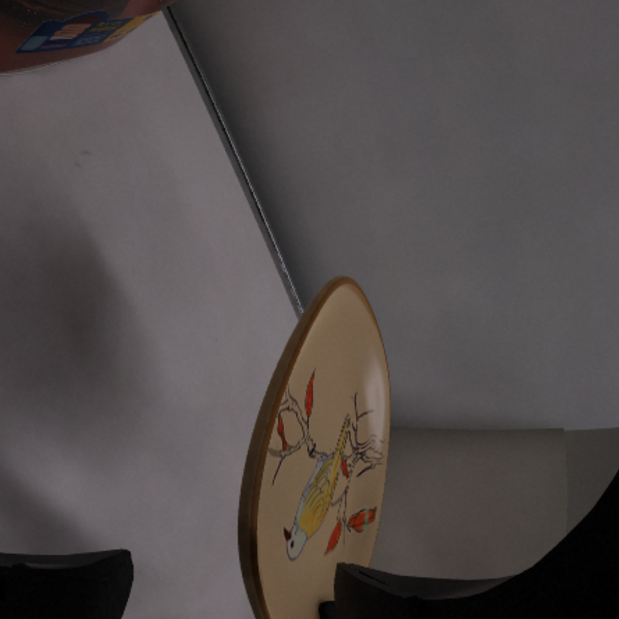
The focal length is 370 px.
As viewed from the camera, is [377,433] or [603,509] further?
[377,433]

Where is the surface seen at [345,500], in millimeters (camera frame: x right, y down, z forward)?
(26, 123, 219)

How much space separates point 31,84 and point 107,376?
28.8 centimetres

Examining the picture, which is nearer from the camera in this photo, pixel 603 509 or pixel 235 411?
pixel 603 509

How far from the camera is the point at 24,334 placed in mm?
232

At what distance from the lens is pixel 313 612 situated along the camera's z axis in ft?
0.50

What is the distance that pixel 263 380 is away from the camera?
0.54m

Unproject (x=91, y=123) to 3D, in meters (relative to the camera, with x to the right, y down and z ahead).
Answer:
(-0.209, -0.185, 0.285)

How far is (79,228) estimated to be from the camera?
28.3 centimetres

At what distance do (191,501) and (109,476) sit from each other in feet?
0.43

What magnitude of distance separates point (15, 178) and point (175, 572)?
46.1 centimetres

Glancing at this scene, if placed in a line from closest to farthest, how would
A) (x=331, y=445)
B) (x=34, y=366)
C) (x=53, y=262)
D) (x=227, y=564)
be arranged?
1. (x=331, y=445)
2. (x=34, y=366)
3. (x=53, y=262)
4. (x=227, y=564)

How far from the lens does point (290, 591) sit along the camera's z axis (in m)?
0.14

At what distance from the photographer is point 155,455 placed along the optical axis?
350mm

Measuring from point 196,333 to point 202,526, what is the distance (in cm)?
25.2

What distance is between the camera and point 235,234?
49.7 cm

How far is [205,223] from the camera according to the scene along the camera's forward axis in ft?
1.44
